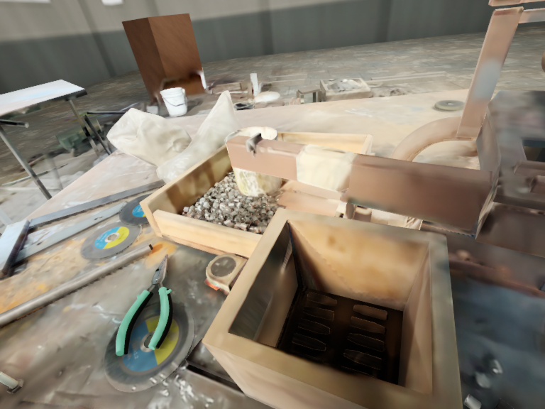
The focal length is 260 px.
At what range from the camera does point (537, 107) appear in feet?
0.924

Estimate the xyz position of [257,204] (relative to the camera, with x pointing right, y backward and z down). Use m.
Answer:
(-0.028, -0.471, 0.001)

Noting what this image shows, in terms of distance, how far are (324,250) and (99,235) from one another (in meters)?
0.421

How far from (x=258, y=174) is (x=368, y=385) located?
0.369 meters

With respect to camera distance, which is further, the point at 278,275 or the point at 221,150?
the point at 221,150

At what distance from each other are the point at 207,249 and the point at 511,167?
0.363 meters

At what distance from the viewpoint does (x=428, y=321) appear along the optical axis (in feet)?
0.535

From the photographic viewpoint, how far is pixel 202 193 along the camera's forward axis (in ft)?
1.716

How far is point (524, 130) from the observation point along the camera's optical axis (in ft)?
0.794

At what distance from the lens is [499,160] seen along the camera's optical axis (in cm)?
21.0

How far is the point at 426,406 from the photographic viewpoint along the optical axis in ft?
0.410

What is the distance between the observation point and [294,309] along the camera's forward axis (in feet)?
0.982

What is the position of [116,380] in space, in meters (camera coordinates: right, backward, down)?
(-0.162, -0.267, 0.183)

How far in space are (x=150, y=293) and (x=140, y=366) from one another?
0.090 meters

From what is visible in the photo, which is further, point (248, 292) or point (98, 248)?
point (98, 248)

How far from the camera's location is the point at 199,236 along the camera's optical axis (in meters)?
0.395
